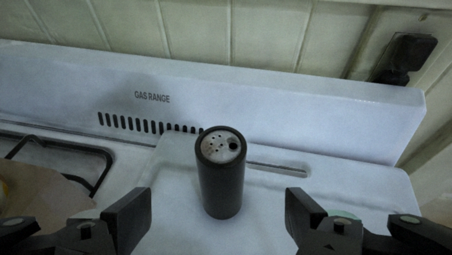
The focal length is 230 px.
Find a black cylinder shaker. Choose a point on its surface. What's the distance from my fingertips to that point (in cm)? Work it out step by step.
Where the fingertips would meet: at (218, 200), depth ≈ 13.0 cm
Black cylinder shaker: at (227, 193), depth ≈ 18.1 cm
Forward = object depth - fingertip depth = 18.1 - 13.0 = 5.1 cm
Right of the fingertips ≈ 0.5 cm
Down from the fingertips ≈ 1.1 cm
Distance = sqrt(forward^2 + right^2 + down^2) = sqrt(5.1^2 + 0.5^2 + 1.1^2) = 5.2 cm
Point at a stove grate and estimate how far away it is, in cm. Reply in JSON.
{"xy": [88, 187], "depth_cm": 28.0}
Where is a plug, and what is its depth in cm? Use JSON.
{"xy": [386, 80], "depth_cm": 25.3}
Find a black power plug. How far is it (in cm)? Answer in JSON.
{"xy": [410, 56], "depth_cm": 22.7}
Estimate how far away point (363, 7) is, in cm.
22.9
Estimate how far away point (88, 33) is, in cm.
30.1
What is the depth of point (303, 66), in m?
0.290
